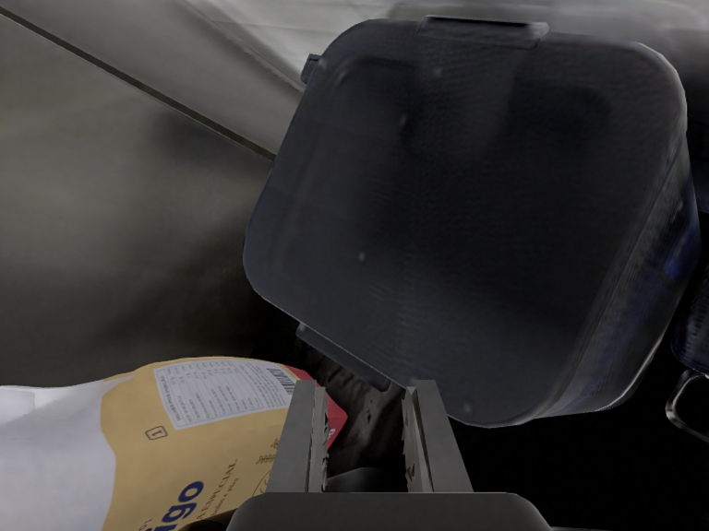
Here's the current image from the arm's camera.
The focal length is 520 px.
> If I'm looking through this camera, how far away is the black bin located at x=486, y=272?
About 17.2 cm
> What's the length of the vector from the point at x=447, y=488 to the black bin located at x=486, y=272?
About 9.5 cm
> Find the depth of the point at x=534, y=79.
About 17.6 cm
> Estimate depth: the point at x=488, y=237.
About 17.4 cm
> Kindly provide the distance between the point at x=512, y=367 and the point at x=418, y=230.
About 5.9 cm
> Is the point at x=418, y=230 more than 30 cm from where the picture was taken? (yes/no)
No
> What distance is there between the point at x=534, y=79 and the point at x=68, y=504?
About 26.1 cm
